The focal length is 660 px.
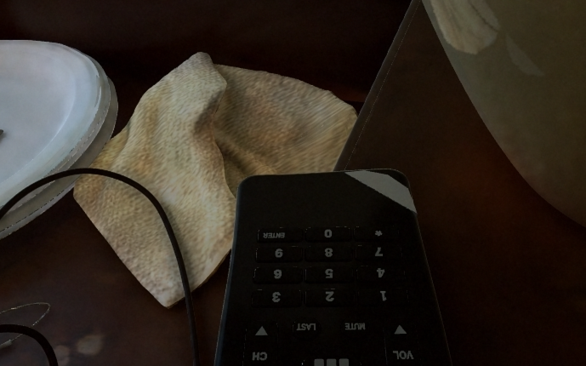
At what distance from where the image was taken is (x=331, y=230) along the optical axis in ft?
0.621

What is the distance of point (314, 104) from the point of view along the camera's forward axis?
44.7 cm

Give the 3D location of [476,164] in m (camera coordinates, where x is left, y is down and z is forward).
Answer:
(-0.068, -0.007, 0.242)

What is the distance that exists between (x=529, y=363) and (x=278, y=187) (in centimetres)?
8.6

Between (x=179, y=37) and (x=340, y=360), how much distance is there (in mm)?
408

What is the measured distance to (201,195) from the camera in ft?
1.325

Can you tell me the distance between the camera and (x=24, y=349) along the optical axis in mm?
369

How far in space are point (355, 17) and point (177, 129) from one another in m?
0.143

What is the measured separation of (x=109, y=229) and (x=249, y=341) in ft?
0.886

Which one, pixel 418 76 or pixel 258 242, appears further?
pixel 418 76

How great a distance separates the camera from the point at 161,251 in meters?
0.393

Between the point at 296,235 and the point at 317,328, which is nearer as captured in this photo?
the point at 317,328

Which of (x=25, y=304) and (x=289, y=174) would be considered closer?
(x=289, y=174)

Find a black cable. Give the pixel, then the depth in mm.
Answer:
(97, 171), 395 mm

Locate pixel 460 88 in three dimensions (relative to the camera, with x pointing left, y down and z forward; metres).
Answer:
(-0.072, -0.041, 0.279)

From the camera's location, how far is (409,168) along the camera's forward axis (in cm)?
24.7

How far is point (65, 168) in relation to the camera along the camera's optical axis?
1.441 ft

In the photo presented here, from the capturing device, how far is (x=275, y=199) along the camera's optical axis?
201 millimetres
